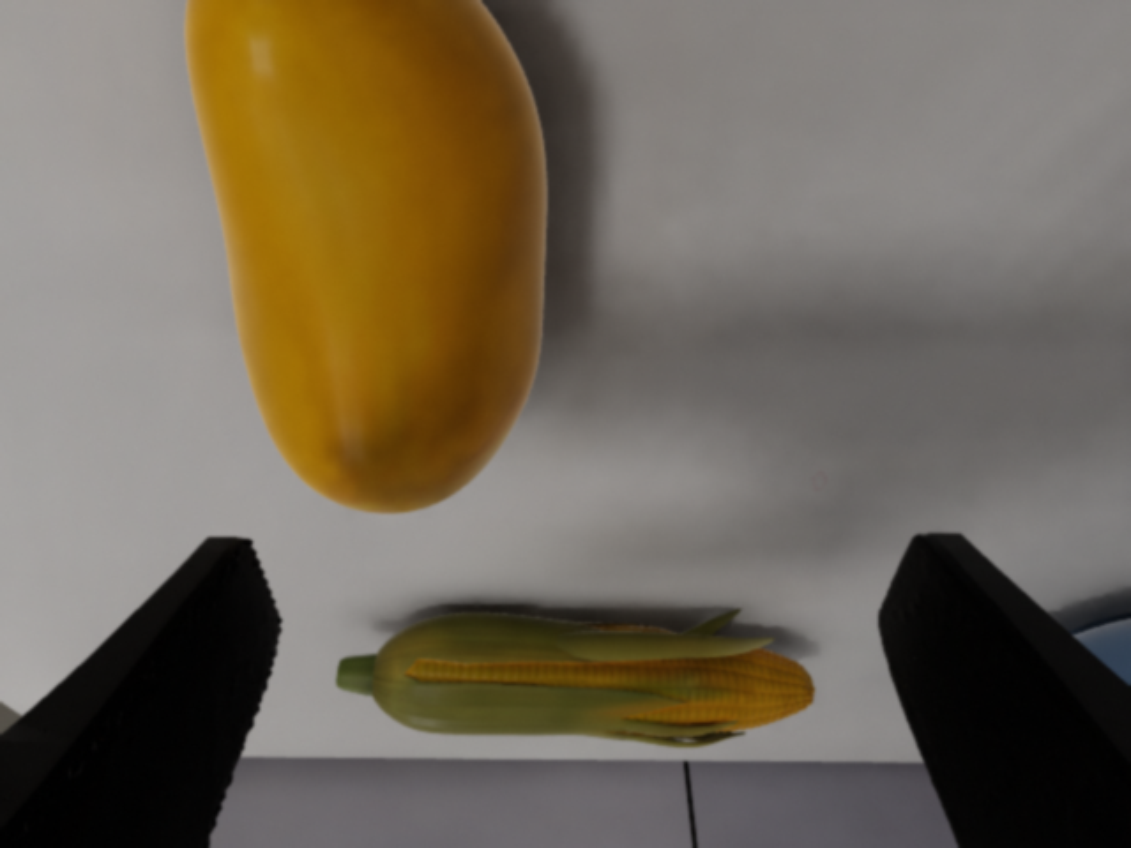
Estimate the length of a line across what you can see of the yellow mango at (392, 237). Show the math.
Real size ≈ 5.3 cm
Endpoints: (228, 269), (547, 208)
Size in pixels = sqrt((547 - 228)^2 + (269 - 208)^2) = 325 px
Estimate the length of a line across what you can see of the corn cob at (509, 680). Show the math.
Real size ≈ 19.8 cm
Endpoints: (335, 684), (811, 675)
Size in pixels = sqrt((811 - 335)^2 + (684 - 675)^2) = 476 px
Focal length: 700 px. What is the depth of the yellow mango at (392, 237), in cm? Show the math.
Distance from the camera = focal length * real size / size in pixels = 700 * 5.3 / 325 = 11.4 cm
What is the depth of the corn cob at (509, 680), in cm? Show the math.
Distance from the camera = focal length * real size / size in pixels = 700 * 19.8 / 476 = 29.1 cm
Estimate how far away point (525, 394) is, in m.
0.149
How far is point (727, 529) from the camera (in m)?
0.253
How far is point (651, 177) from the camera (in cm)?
15.1
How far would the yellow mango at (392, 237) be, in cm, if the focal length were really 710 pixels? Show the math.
Distance from the camera = focal length * real size / size in pixels = 710 * 5.3 / 325 = 11.6 cm
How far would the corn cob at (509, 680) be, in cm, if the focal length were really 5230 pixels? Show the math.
Distance from the camera = focal length * real size / size in pixels = 5230 * 19.8 / 476 = 217.6 cm
